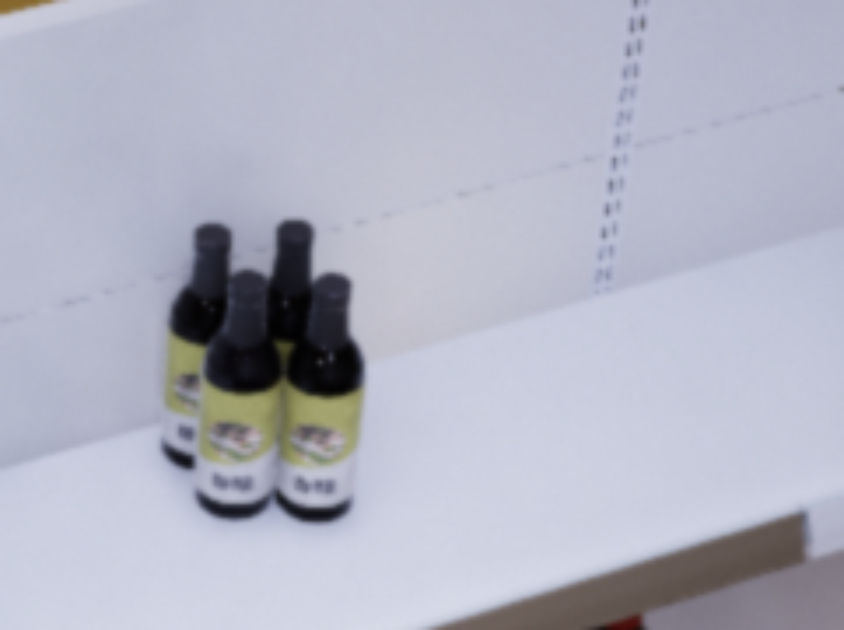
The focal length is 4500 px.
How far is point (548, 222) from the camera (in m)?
4.11
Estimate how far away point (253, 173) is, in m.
3.91
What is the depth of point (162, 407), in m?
3.98
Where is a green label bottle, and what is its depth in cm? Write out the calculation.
Location: (243, 379)
Edges: (199, 392), (279, 398)
Apparent size = sqrt((279 - 199)^2 + (398 - 392)^2) = 80 px
True size: about 6.8 cm
Depth = focal length * true size / apparent size = 4500 * 6.8 / 80 = 382.5 cm
